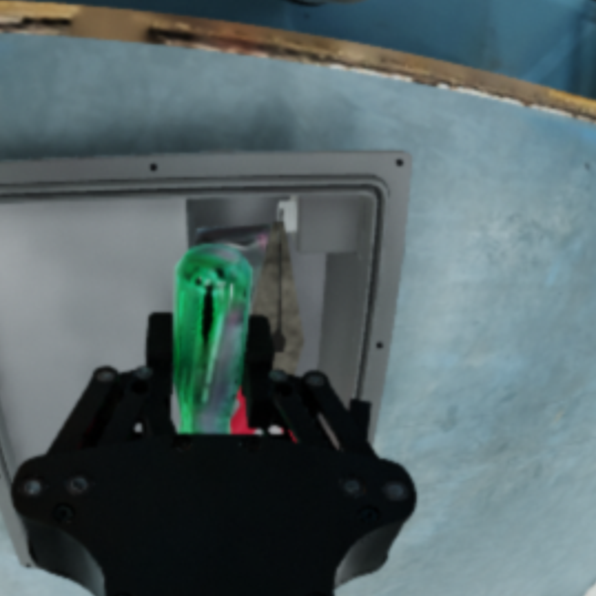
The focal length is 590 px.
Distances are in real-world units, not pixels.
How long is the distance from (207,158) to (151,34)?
0.055m

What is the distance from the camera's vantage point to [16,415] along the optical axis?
225 millimetres

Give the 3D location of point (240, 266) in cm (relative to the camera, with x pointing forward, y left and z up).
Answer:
(15.4, 1.5, 0.8)

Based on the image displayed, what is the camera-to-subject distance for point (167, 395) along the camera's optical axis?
0.501 feet

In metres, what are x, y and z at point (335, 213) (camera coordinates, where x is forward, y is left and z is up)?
(0.209, -0.014, 0.030)

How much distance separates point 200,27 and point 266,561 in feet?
0.573

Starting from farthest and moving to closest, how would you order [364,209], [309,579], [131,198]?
[364,209], [131,198], [309,579]

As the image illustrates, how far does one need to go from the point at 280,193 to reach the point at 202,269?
50 millimetres

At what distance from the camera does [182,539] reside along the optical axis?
0.112m

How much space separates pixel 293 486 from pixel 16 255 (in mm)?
130

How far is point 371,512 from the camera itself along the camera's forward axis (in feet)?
0.409

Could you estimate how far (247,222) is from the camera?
0.747 ft

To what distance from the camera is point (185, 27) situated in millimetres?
194

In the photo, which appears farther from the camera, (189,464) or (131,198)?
(131,198)

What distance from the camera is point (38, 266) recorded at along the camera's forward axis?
0.195 m

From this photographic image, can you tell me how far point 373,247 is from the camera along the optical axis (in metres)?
0.202

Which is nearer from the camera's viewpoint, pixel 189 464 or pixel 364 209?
pixel 189 464
